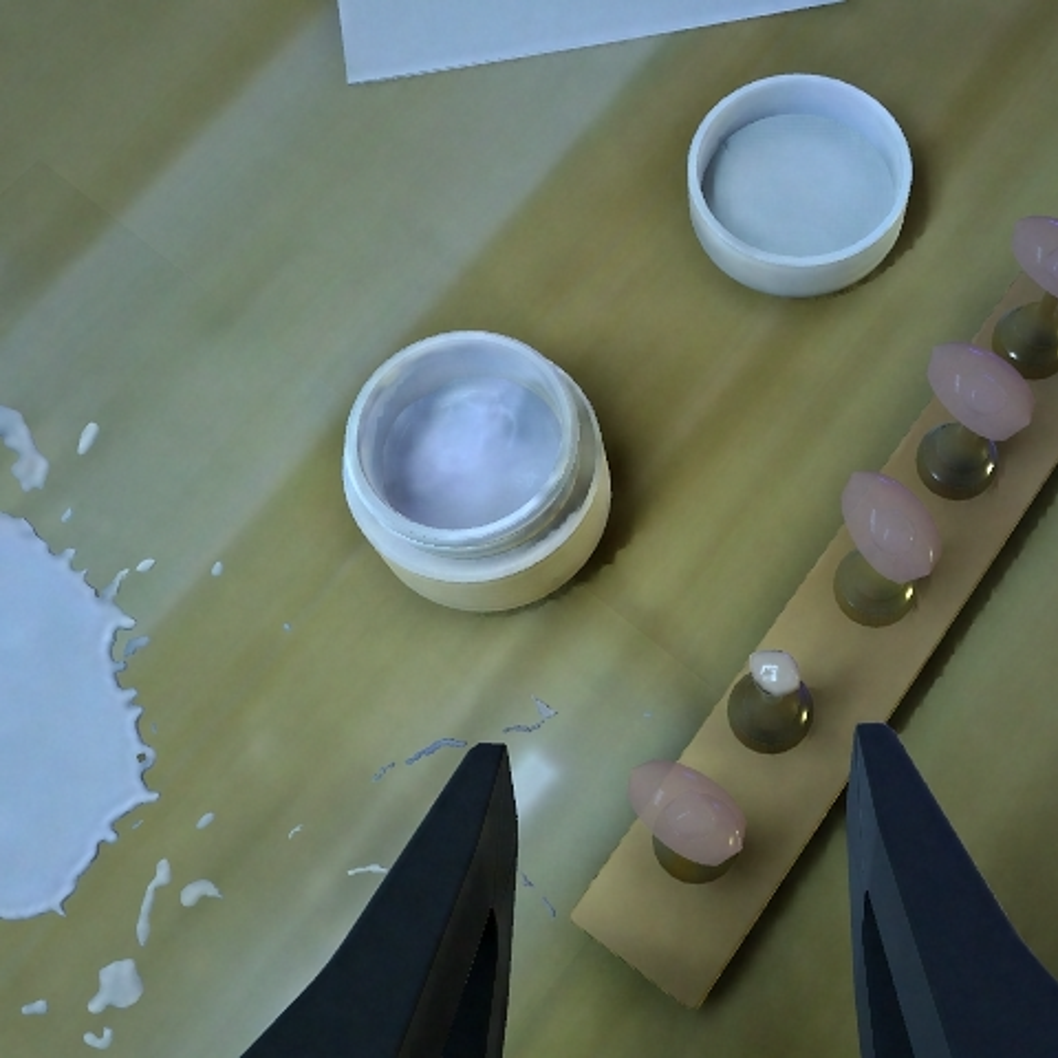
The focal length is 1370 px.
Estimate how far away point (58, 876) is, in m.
0.180
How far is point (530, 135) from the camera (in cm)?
21.8
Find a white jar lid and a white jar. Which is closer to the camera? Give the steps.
White jar lid: pixel (790, 217), depth ≈ 20.8 cm
White jar: pixel (486, 446), depth ≈ 18.7 cm
Depths: 18.7 < 20.8
Closer to the camera: white jar
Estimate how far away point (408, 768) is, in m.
0.185
